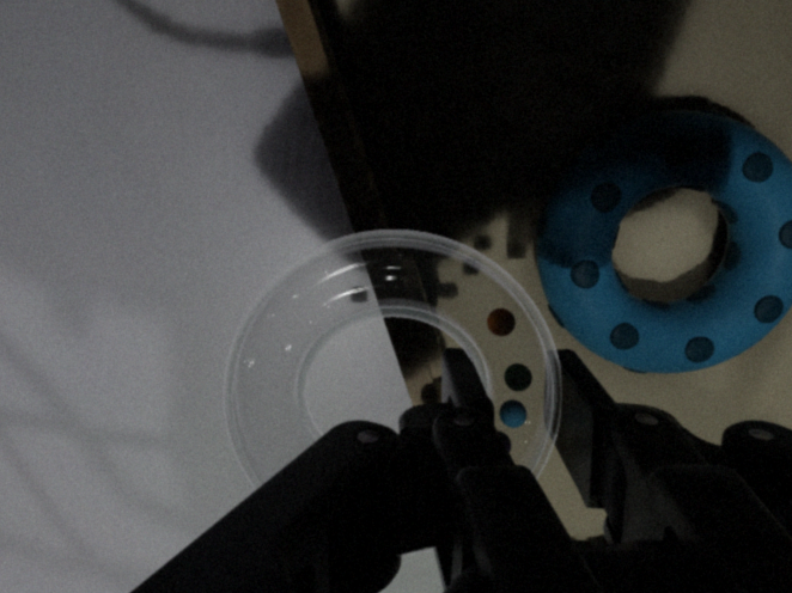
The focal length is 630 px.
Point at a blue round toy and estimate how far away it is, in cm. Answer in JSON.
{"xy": [602, 323], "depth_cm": 22.0}
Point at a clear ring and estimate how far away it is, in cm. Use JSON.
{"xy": [251, 378], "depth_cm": 14.4}
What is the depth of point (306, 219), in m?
0.244
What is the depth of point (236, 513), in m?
0.092
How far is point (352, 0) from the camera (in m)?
0.224
